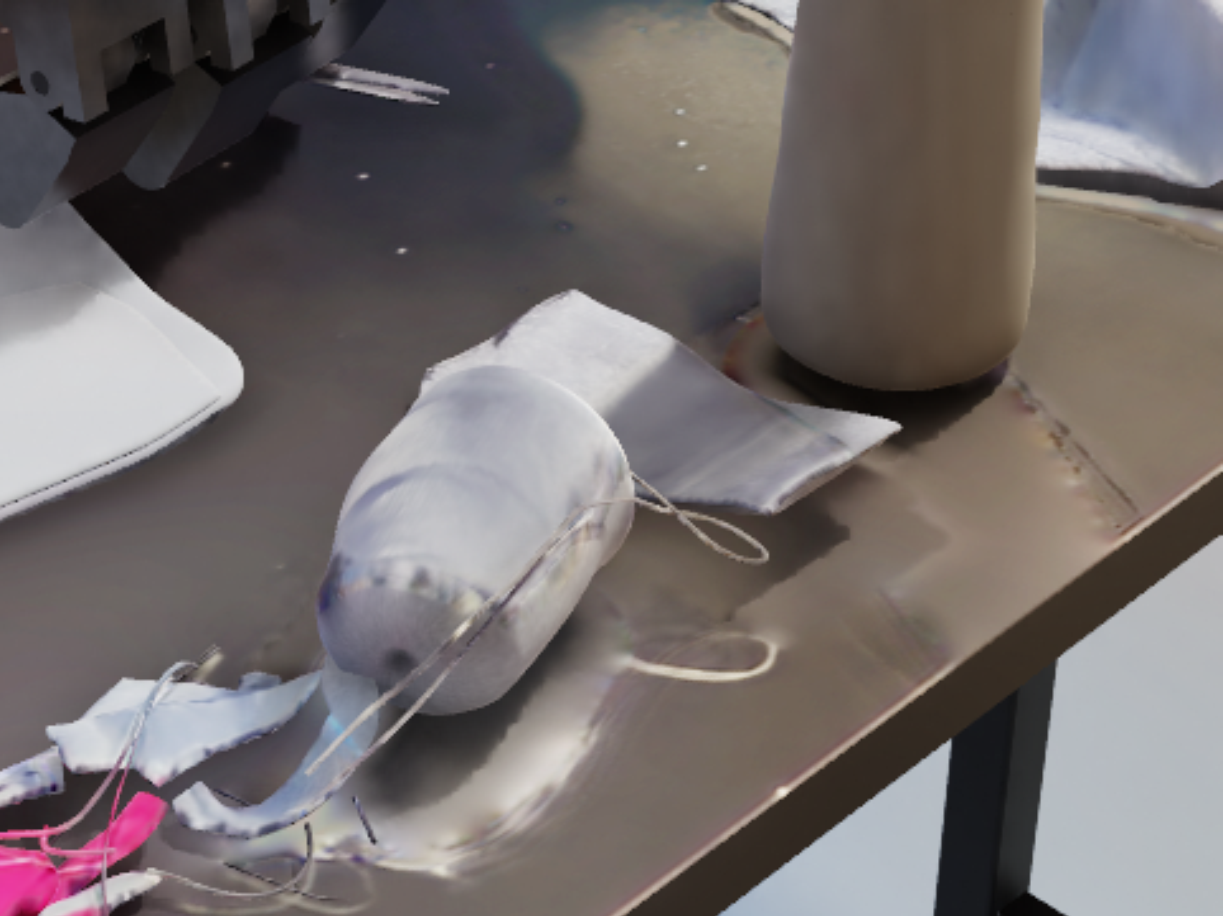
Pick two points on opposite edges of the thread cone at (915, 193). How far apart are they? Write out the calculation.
Actual size ≈ 5.0 cm
Opposite edges: (771, 188), (1035, 198)
Size in pixels = √((1035 - 771)² + (198 - 188)²) = 264 px
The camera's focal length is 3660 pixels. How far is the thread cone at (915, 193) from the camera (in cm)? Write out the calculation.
Depth = focal length × actual size / size in pixels = 3660 × 5.0 / 264 = 69.3 cm
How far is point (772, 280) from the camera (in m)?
0.718
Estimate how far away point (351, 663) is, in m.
0.636
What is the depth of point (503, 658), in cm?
62.8
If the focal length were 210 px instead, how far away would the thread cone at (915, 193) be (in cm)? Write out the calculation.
Depth = focal length × actual size / size in pixels = 210 × 5.0 / 264 = 4.0 cm
